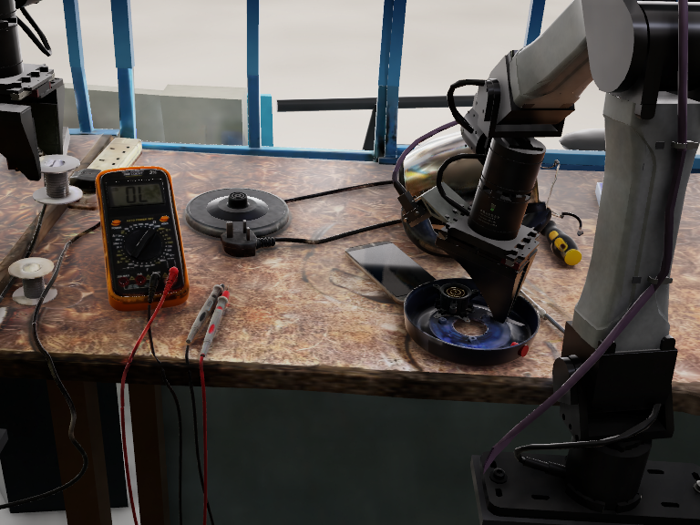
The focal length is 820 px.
Between the black cord at pixel (46,292) and the black bar at pixel (360,104), what's the distance?
Answer:
~41.4 inches
Hey, which is nearer the camera, the black cord at pixel (46,292) or the black bar at pixel (360,104)?
Answer:
The black cord is closer to the camera.
How far does the camera sit from the black kettle base connector at pixel (458,294)?
Answer:
The black kettle base connector at pixel (458,294) sits about 37.7 inches away.
Need to know the nearer one: the smartphone at pixel (368,259) or the white solder spool at pixel (54,169).
Answer:
The white solder spool is the nearer one.
